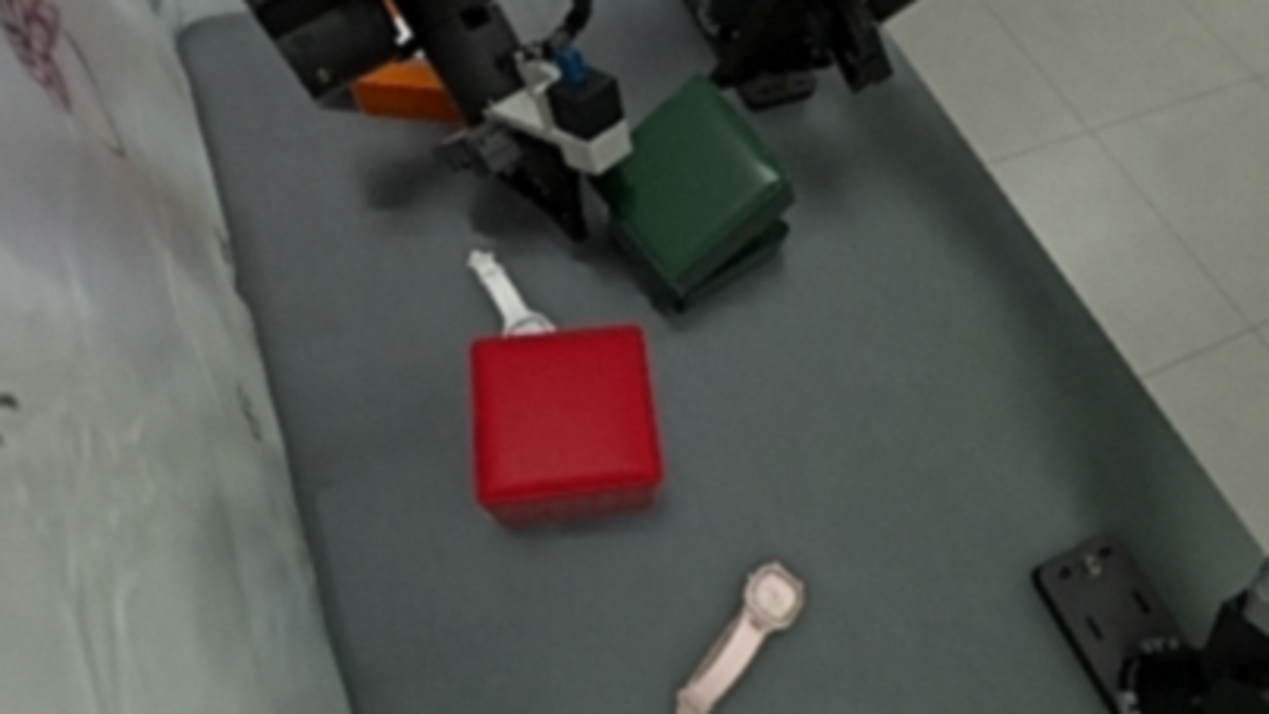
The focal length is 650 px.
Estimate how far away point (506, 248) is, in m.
0.50
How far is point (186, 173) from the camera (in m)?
0.42
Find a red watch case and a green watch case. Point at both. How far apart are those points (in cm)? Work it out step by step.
Red watch case: at (534, 393), depth: about 36.9 cm
Green watch case: at (694, 155), depth: about 41.2 cm
Offset in the image plane: about 17.7 cm
Depth offset = 41.2 - 36.9 = 4.3 cm
Total distance = sqrt(offset in the image plane^2 + depth offset^2) = sqrt(17.7^2 + 4.3^2) = 18.2 cm
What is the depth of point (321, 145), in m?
0.52
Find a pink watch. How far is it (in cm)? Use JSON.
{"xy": [775, 587], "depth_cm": 40.2}
